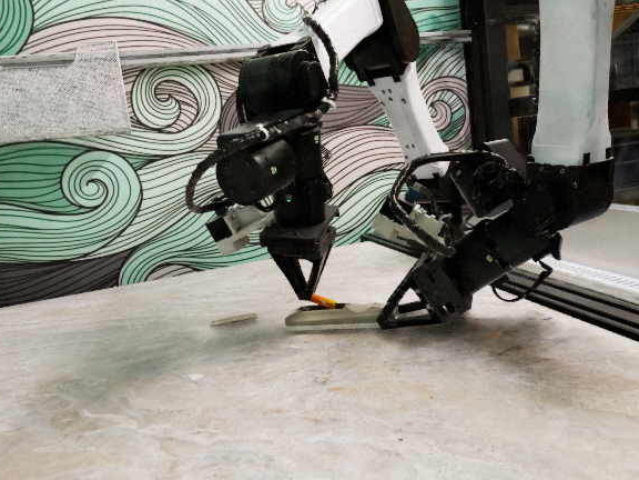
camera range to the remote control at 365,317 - 710 millimetres
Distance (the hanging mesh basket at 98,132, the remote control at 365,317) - 657 millimetres
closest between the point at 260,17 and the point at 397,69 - The point at 397,69
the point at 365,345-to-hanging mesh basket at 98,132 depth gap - 446 millimetres
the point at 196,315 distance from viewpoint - 877 millimetres
